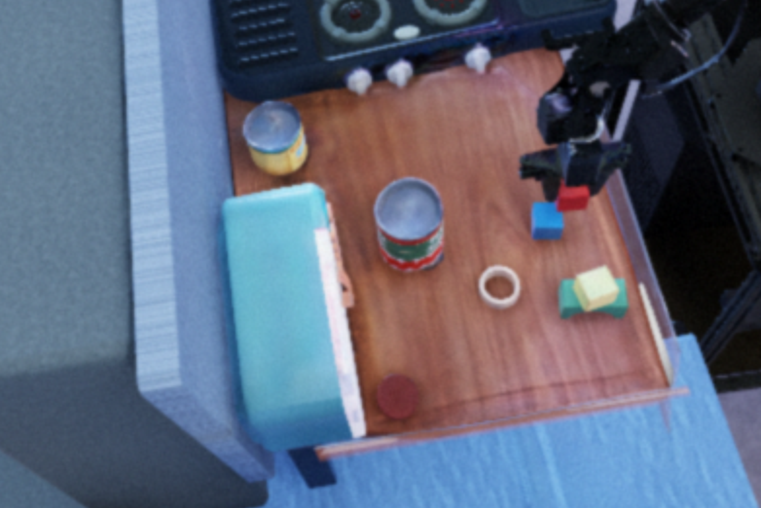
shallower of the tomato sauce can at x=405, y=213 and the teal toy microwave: teal toy microwave
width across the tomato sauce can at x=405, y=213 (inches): 2.6
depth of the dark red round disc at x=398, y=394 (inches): 34.4
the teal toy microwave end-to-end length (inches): 9.3
